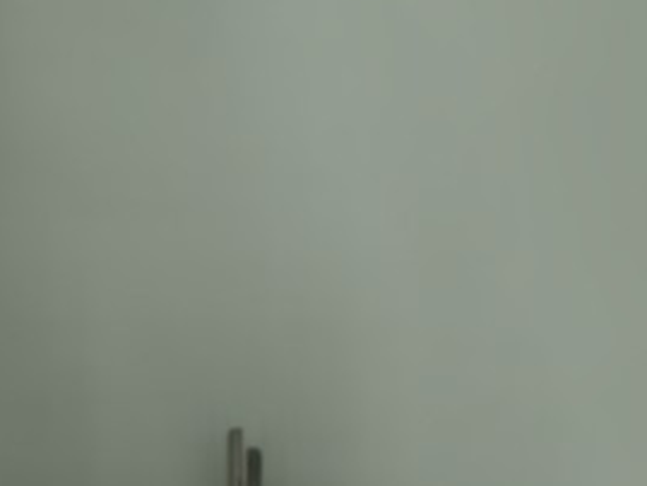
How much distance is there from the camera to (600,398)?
109 millimetres

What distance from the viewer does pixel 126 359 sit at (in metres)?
0.109

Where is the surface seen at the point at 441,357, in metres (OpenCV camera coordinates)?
(0.012, 0.012, 0.110)

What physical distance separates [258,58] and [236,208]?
1.7 cm

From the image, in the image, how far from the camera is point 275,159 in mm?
115

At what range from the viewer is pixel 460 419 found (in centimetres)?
10.9

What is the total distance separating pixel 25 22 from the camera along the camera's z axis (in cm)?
11.9

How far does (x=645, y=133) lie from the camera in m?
0.117

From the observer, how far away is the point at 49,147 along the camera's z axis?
4.53 inches

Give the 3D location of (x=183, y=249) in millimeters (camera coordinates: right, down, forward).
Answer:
(-14, 1, 113)

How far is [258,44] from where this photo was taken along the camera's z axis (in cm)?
11.8

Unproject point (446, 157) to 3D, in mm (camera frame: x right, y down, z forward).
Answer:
(13, -9, 116)

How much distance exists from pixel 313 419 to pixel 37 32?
0.166 ft

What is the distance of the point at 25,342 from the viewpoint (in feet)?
0.360
